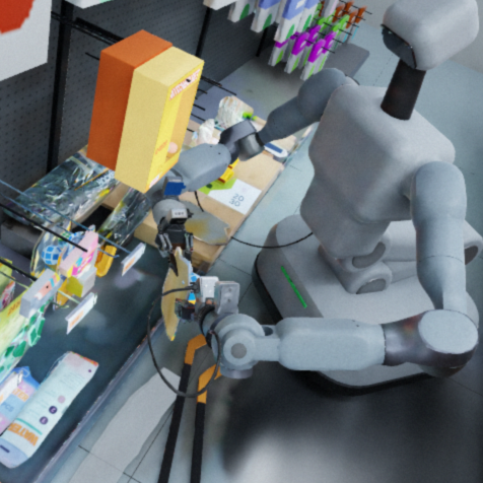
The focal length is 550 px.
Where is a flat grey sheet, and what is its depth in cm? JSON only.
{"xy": [146, 412], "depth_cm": 138.5}
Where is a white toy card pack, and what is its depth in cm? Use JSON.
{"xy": [45, 406], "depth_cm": 114.0}
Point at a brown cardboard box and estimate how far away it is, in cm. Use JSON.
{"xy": [204, 258], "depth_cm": 158.5}
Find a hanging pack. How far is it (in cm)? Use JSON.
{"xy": [80, 266], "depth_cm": 101.9}
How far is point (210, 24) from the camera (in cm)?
218.3
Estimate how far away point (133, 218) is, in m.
1.547
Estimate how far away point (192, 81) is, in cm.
112.7
